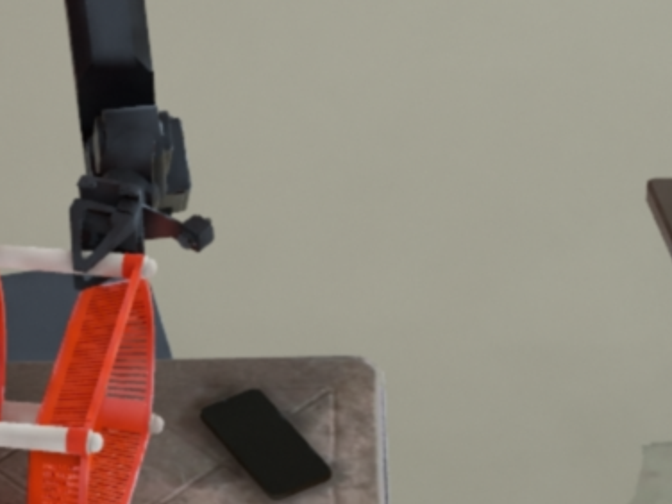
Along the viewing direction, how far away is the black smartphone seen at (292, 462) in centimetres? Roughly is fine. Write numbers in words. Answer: four hundred fourteen centimetres
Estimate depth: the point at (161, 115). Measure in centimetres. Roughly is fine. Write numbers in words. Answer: four hundred twelve centimetres
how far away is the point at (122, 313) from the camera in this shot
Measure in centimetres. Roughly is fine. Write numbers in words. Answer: three hundred eighty-eight centimetres
